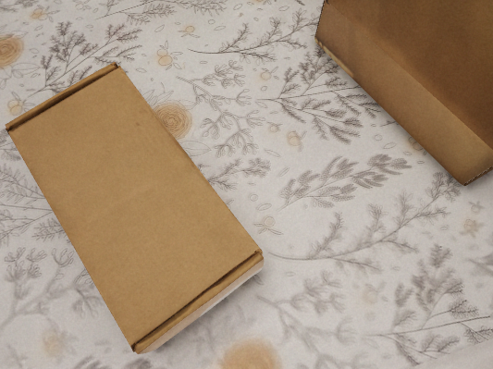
Planning a pinch grasp on the closed brown box at (x=182, y=245): how wide is it? Reply in plain English. It's about 0.092 metres across.
Along the viewing direction, how far away is the closed brown box at (x=182, y=245)? Reply in plain English. The closed brown box at (x=182, y=245) sits about 0.221 metres away.
